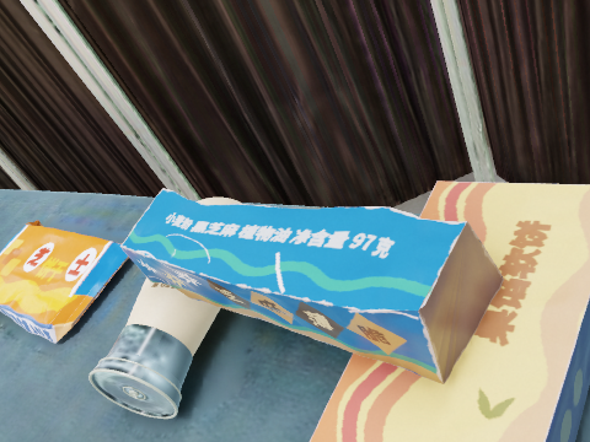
The nearer to the camera, of the cream bottle at [177, 312] and point [300, 298], is point [300, 298].
In camera coordinates, point [552, 70] has a depth of 0.735 m.
The camera sees the blue cookie box at [302, 269] at a depth of 0.255 m.
The camera sees point [5, 84] at a depth of 0.920 m.
Seen from the camera, point [291, 378] lies at a depth of 0.331 m.
